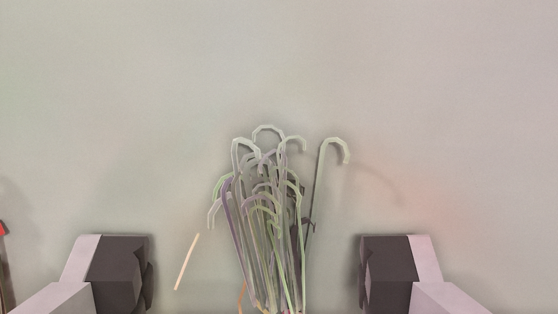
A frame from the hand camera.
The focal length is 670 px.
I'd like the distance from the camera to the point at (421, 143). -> 14.3 centimeters
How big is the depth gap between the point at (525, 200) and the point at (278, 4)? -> 2.2 centimeters
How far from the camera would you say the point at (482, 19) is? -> 12.8 centimeters
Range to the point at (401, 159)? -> 14.5 centimeters
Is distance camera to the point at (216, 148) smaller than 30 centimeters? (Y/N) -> Y
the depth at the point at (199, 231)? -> 15.7 centimeters
